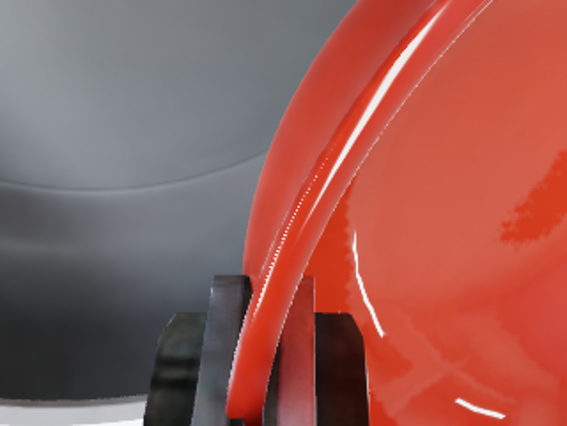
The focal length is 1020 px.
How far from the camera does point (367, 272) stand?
197mm

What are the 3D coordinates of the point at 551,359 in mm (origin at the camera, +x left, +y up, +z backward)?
(-60, -33, -226)

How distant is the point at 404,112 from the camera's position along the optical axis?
0.596 feet

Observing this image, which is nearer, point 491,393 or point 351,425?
point 351,425

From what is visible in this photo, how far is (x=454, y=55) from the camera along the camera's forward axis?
0.180m

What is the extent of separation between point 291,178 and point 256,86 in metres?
0.179

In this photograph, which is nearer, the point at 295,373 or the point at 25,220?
the point at 295,373

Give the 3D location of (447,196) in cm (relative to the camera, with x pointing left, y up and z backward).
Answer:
(-3.2, 0.3, -19.8)

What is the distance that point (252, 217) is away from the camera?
5.98 inches

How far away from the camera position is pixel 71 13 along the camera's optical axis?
276 mm

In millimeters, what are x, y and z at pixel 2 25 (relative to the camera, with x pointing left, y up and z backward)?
(74, 49, -270)

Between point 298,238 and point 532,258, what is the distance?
0.116m

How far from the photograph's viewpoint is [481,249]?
211 millimetres

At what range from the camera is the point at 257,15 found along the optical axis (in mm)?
299

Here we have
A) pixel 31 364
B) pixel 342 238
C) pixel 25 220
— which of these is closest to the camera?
pixel 342 238

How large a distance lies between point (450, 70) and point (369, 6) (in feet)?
0.152

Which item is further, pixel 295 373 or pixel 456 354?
pixel 456 354

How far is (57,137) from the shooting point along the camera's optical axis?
0.962ft

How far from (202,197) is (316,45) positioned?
0.059 metres

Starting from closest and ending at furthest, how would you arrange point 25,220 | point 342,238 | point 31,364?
point 342,238 < point 31,364 < point 25,220

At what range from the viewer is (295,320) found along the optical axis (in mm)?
141

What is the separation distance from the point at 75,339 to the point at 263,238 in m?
0.161

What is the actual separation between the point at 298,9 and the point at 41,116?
0.081m
